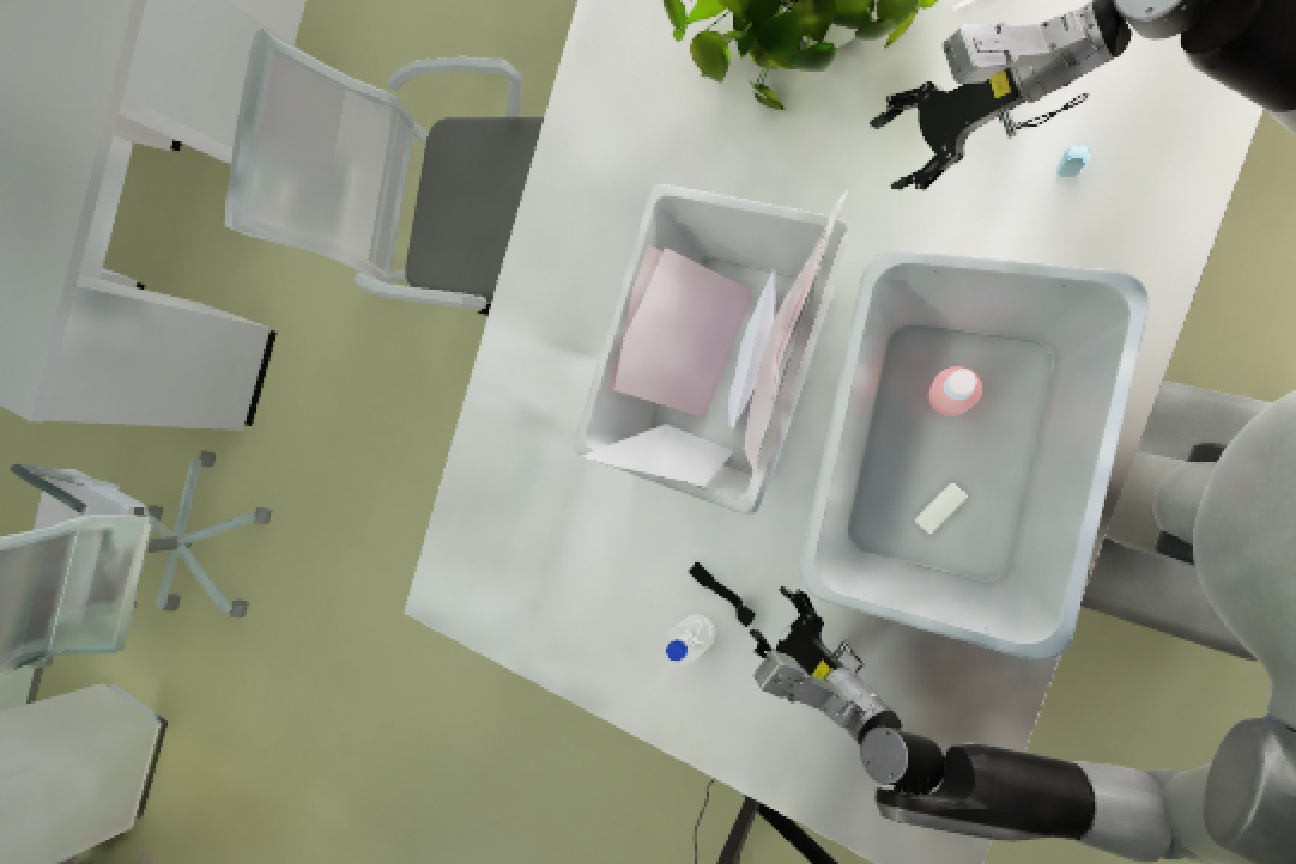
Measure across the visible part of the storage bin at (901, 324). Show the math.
Real size ≈ 43.7 cm
Edges: (927, 630), (1012, 261)
Apparent size = √((1012 − 927)² + (630 − 261)²) = 379 px
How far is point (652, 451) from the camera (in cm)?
97.8
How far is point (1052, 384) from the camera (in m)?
0.981
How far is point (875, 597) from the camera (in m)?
0.843
